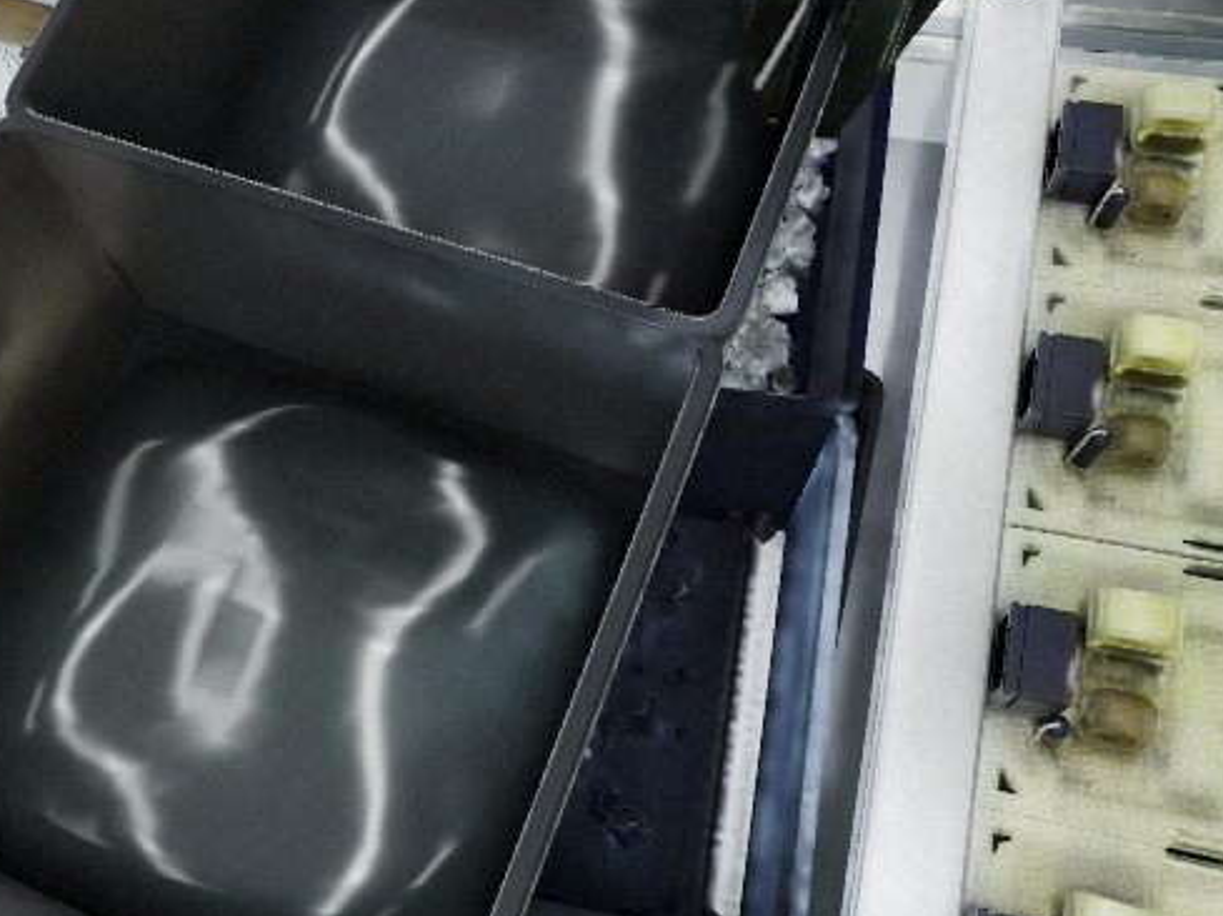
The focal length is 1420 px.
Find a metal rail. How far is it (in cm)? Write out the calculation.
Location: (961, 301)
Endpoints: (915, 382), (1017, 394)
Apparent size = sqrt((1017 - 915)^2 + (394 - 382)^2) = 103 px
Real size ≈ 2.4 cm
Depth = focal length * real size / apparent size = 1420 * 2.4 / 103 = 33.1 cm
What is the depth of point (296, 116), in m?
0.268
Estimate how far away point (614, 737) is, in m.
0.320
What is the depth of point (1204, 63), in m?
0.392
